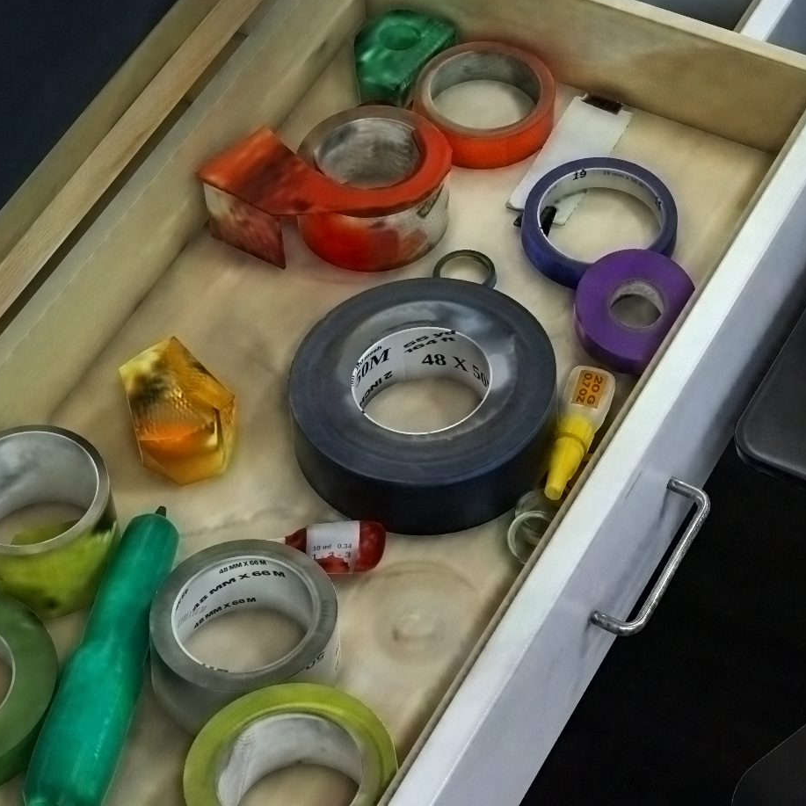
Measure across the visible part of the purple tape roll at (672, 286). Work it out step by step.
Real size ~ 7.4 cm
Opposite edges: (591, 358), (657, 252)
Size in pixels = sqrt((657 - 591)**2 + (358 - 252)**2) = 125 px
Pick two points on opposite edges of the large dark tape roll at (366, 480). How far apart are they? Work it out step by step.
Real size ~ 15.0 cm
Opposite edges: (289, 406), (557, 406)
Size in pixels = 557 - 289 = 268 px
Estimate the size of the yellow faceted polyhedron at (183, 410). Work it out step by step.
Real size ~ 8.3 cm
Opposite edges: (166, 339), (201, 480)
Size in pixels = sqrt((201 - 166)**2 + (480 - 339)**2) = 145 px
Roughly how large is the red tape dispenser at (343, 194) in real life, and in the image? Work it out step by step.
Real size ~ 15.2 cm
Opposite edges: (209, 220), (449, 174)
Size in pixels = sqrt((449 - 209)**2 + (220 - 174)**2) = 244 px
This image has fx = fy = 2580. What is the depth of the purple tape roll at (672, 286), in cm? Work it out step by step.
Depth = focal length * real size / size in pixels = 2580 * 7.4 / 125 = 152.7 cm
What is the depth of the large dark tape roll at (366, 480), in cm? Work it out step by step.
Depth = focal length * real size / size in pixels = 2580 * 15.0 / 268 = 144.4 cm
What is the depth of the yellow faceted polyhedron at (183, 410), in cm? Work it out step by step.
Depth = focal length * real size / size in pixels = 2580 * 8.3 / 145 = 147.7 cm
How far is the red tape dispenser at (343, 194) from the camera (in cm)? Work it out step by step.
Depth = focal length * real size / size in pixels = 2580 * 15.2 / 244 = 160.7 cm
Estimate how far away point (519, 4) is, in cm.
163.1
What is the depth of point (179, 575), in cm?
136.9
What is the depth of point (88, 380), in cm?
152.1
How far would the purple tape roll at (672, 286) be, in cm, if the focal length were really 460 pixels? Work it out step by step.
Depth = focal length * real size / size in pixels = 460 * 7.4 / 125 = 27.2 cm
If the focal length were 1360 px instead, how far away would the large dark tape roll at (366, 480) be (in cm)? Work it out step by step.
Depth = focal length * real size / size in pixels = 1360 * 15.0 / 268 = 76.1 cm
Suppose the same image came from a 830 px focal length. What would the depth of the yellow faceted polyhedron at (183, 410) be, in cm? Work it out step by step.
Depth = focal length * real size / size in pixels = 830 * 8.3 / 145 = 47.5 cm
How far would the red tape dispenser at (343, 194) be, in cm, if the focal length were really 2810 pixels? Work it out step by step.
Depth = focal length * real size / size in pixels = 2810 * 15.2 / 244 = 175.0 cm
